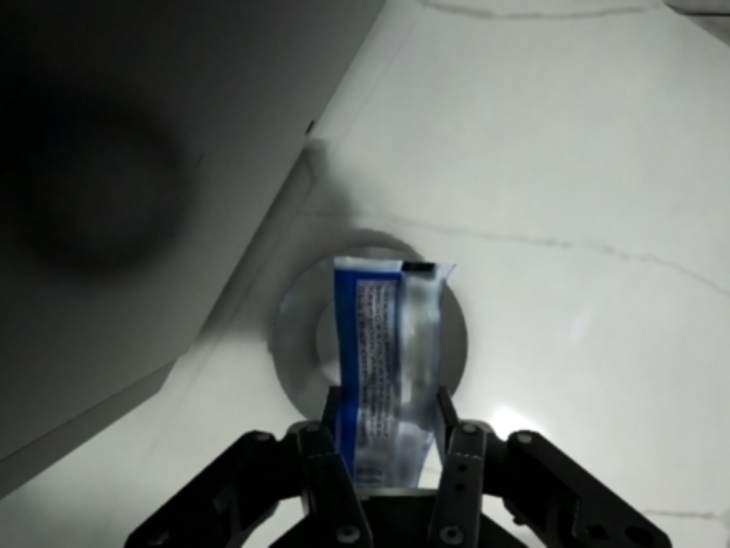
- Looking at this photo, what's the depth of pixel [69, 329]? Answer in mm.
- 155 mm
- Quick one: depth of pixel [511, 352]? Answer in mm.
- 339 mm
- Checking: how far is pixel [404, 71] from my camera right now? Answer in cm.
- 33.2 cm
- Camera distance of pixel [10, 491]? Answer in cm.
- 18.1 cm
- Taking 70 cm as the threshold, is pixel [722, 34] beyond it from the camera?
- No
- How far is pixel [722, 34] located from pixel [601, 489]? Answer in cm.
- 35.7 cm
